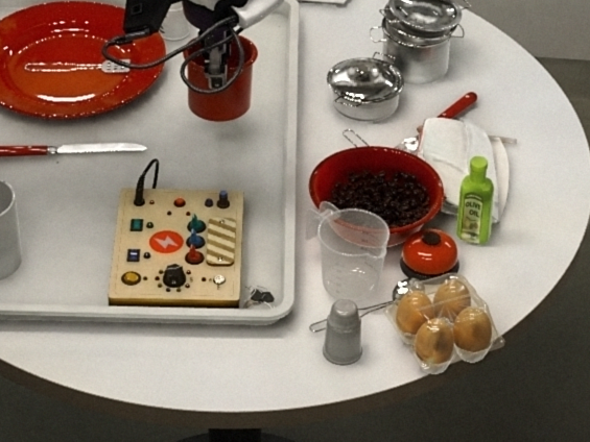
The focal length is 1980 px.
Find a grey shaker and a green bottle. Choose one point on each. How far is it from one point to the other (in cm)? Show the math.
Grey shaker: at (349, 350), depth: about 221.3 cm
Green bottle: at (478, 216), depth: about 237.0 cm
Difference in the image plane: about 20.4 cm
Depth difference = 237.0 - 221.3 = 15.7 cm
Straight-line distance = sqrt(difference in the image plane^2 + depth difference^2) = sqrt(20.4^2 + 15.7^2) = 25.7 cm
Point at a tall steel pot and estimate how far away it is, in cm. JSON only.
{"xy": [421, 72], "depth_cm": 264.2}
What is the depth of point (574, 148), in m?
2.56
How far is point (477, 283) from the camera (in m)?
2.35
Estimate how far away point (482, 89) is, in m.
2.66
